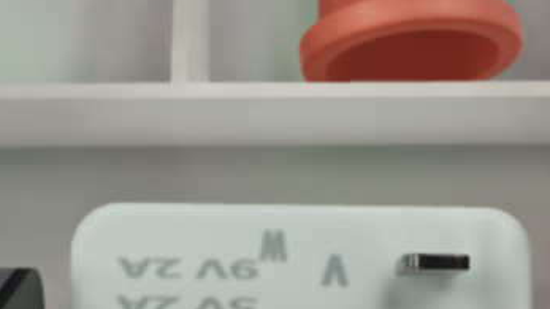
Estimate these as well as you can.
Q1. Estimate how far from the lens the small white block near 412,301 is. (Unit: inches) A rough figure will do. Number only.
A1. 5

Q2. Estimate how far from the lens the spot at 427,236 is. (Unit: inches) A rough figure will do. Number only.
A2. 5

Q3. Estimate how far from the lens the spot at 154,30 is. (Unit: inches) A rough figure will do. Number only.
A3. 8

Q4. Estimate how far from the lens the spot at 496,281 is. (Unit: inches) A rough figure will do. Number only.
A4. 5

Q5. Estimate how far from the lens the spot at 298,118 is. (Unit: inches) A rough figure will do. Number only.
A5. 7

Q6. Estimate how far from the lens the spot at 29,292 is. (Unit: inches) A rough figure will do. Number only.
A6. 5

